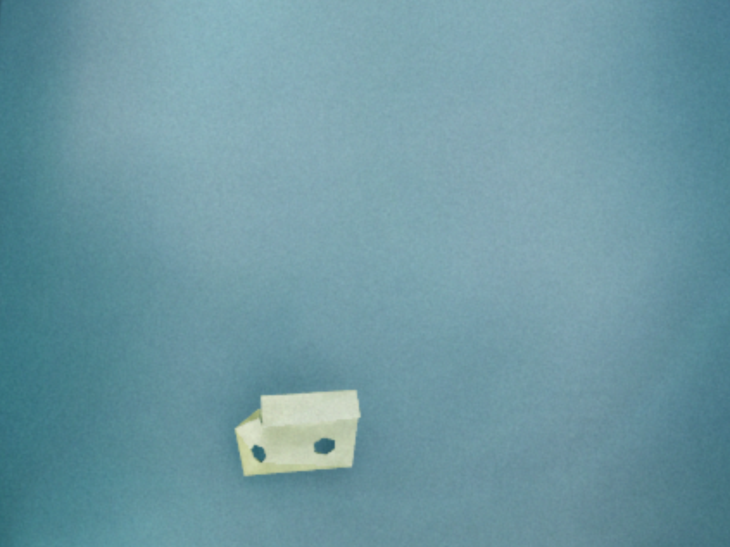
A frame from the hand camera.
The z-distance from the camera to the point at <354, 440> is 12.9 cm.
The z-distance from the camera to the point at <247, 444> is 12.8 cm.
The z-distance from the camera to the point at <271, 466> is 12.8 cm.
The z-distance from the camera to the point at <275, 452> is 12.8 cm.
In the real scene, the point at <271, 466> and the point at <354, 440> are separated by 0.9 cm, point to point.
